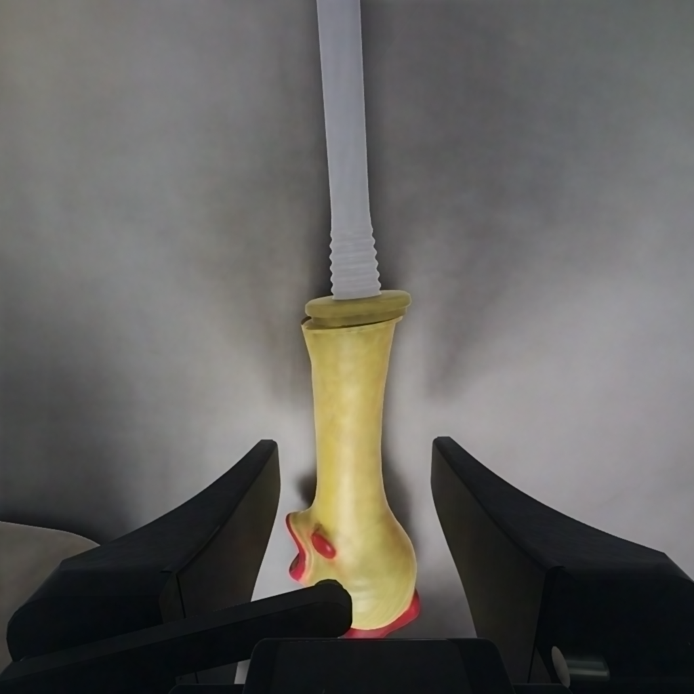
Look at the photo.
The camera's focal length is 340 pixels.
Q1. Along the viewing direction, how far away is the spot at (x=257, y=329)?
[A] 137 millimeters
[B] 554 millimeters
[C] 276 millimeters
[D] 68 millimeters
A1. A

Q2. Checking: how far is the spot at (x=482, y=577) from my camera right now?
[A] 18 millimeters
[B] 38 millimeters
[C] 79 millimeters
[D] 166 millimeters
A2. C

Q3. Can you tell if the spot at (x=425, y=578) is closer to the camera than the spot at (x=261, y=109)?
[A] Yes
[B] No
A3. B

Q4. Do you think the spot at (x=66, y=514) or the spot at (x=373, y=453) is closer to the camera?
[A] the spot at (x=66, y=514)
[B] the spot at (x=373, y=453)
A4. B

Q5. What's the z-distance of the spot at (x=28, y=66) from the camera?
[A] 113 millimeters
[B] 53 millimeters
A5. A

Q6. Tell me how far it is between the spot at (x=482, y=577) and the spot at (x=373, y=453).
[A] 31 millimeters
[B] 52 millimeters
[C] 19 millimeters
A6. B

